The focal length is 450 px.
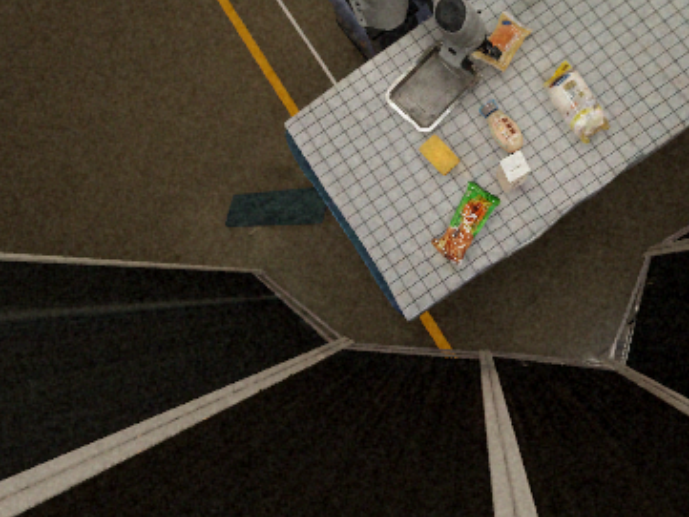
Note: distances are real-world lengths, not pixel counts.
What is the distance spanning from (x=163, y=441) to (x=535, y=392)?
907 millimetres

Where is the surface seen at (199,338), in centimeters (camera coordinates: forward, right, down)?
(127.4, -34.8, 20.0)

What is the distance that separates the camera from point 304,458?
772mm

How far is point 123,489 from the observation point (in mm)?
685

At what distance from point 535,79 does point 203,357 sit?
1.170 meters

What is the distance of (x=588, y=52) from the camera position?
115.1cm

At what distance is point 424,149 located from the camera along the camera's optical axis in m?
1.248

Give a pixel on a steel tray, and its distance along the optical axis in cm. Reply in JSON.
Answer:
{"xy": [417, 103], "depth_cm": 128.8}

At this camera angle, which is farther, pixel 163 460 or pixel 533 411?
pixel 533 411

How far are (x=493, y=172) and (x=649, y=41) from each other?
592mm

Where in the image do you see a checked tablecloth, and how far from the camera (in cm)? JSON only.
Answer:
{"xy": [640, 39], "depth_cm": 111.0}

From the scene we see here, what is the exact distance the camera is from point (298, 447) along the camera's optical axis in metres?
0.818

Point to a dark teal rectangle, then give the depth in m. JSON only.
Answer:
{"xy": [262, 208], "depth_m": 2.208}

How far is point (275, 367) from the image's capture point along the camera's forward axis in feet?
4.504

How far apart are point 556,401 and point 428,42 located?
42.82 inches

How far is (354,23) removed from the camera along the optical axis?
1744mm

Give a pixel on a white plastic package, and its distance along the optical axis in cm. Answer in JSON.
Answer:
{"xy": [586, 121], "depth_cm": 109.1}

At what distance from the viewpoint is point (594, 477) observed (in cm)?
66.7

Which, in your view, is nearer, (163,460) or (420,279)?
(163,460)

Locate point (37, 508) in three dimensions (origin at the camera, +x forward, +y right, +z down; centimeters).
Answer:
(64.0, -34.9, 29.4)

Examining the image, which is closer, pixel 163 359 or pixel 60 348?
pixel 60 348
